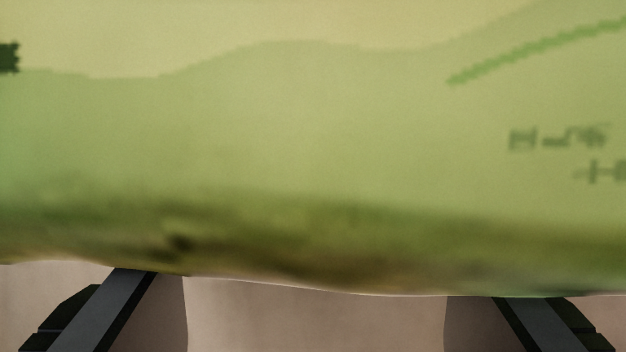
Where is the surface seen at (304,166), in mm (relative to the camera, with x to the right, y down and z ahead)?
(-1, -1, 50)

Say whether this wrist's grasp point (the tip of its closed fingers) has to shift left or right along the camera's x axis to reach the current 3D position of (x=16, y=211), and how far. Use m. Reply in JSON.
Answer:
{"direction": "left", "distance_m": 0.039}

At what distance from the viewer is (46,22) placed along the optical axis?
55mm

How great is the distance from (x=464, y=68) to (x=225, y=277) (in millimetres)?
40

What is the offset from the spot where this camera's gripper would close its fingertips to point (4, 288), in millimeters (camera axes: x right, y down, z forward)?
(-116, 19, 99)

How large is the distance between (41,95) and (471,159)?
0.051 metres

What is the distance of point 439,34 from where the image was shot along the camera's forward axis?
4.6 cm

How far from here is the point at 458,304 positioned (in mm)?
71

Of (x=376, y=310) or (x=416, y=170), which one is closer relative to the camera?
(x=416, y=170)

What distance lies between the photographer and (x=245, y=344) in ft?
0.514

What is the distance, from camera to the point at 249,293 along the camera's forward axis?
0.157 meters

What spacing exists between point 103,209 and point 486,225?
4.5cm

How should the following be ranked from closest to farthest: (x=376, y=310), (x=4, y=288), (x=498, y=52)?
(x=498, y=52), (x=376, y=310), (x=4, y=288)

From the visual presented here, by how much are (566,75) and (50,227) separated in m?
0.062

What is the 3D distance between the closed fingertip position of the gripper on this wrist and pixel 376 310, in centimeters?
8.3

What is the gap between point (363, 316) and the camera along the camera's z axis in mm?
151

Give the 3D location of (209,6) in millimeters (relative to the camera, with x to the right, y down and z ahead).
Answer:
(-11, -19, 51)

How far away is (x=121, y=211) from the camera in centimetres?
5.7

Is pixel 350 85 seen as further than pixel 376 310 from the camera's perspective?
No

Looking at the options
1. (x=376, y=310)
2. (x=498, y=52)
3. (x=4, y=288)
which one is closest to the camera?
(x=498, y=52)

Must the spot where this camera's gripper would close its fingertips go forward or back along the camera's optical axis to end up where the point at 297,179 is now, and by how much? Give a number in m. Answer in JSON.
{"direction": "back", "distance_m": 0.022}

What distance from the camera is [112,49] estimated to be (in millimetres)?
54

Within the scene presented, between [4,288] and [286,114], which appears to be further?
[4,288]

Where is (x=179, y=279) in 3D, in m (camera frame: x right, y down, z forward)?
(-0.022, 0.017, 0.074)

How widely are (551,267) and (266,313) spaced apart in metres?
0.121

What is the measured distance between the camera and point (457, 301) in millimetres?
72
